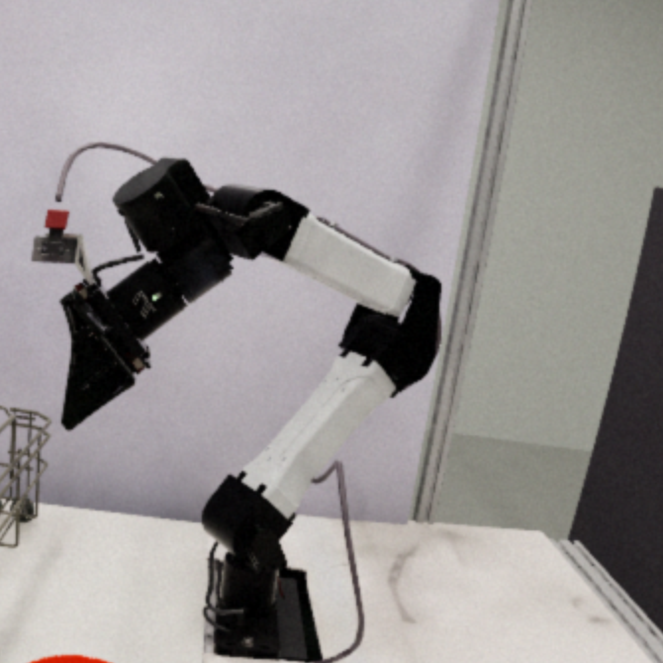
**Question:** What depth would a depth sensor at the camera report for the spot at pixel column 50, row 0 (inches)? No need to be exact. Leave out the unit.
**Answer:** 39

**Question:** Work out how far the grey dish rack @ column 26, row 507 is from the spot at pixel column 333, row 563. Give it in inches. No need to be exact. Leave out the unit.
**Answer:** 17

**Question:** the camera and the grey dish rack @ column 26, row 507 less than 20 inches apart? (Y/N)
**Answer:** N

